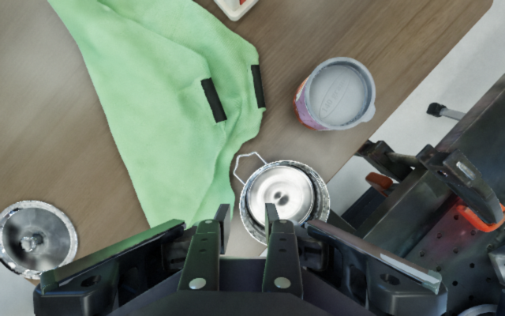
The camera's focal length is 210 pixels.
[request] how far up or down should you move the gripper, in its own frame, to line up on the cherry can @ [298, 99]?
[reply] Approximately 10.2 centimeters up.
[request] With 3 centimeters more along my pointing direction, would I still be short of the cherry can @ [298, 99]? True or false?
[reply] True.
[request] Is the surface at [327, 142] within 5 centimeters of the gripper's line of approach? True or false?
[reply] False.
